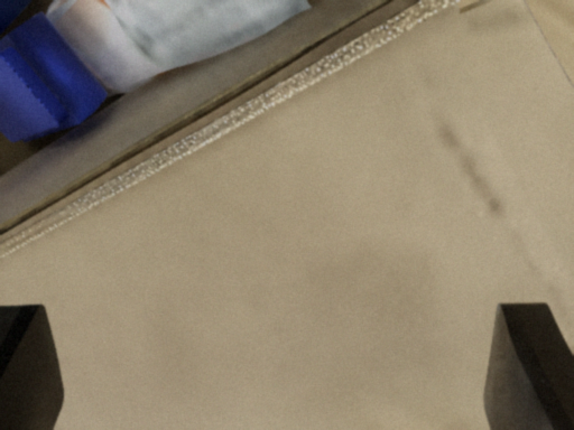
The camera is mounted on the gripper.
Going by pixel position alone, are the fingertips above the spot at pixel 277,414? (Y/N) Y
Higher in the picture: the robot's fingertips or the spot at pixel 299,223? the spot at pixel 299,223
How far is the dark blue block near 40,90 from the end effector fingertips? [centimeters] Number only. 12.9
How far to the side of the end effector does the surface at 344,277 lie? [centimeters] 1.4 right
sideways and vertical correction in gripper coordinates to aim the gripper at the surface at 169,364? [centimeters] 2.8 left / 4.4 down
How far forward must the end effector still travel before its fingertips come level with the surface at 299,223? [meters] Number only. 0.028
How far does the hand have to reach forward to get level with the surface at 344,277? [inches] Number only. 1.1
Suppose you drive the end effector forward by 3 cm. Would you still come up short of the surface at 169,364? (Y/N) Y
